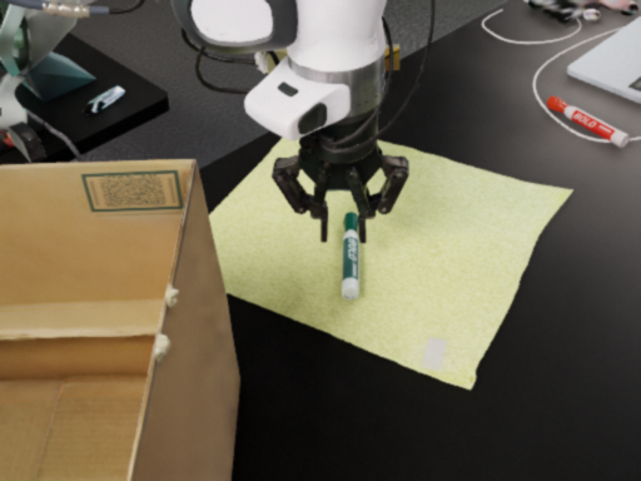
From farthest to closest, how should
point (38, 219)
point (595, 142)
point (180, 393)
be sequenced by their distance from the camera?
1. point (595, 142)
2. point (38, 219)
3. point (180, 393)

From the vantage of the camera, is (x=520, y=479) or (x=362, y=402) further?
(x=362, y=402)

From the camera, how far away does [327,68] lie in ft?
2.188

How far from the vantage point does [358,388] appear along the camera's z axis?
75.0cm

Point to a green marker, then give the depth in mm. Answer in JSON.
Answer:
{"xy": [349, 254], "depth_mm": 855}

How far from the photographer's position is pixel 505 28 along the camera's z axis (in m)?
1.255

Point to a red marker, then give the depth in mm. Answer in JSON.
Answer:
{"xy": [585, 118], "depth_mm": 1034}

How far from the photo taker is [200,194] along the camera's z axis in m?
0.597

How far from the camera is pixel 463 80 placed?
3.756ft

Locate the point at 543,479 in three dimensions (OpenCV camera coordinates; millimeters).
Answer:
(190, 202, 673)

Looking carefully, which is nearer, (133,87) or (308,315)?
(308,315)

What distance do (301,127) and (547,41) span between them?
68.5 centimetres

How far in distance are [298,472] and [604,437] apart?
0.271 meters

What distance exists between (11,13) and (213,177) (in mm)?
296

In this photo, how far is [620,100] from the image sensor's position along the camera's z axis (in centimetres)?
109.0

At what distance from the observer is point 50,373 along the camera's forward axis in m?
0.758

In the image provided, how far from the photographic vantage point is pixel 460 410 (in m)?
0.727

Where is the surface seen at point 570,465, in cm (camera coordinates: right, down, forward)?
(21.5, 19.3, 68.1)

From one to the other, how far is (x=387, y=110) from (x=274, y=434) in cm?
53.5
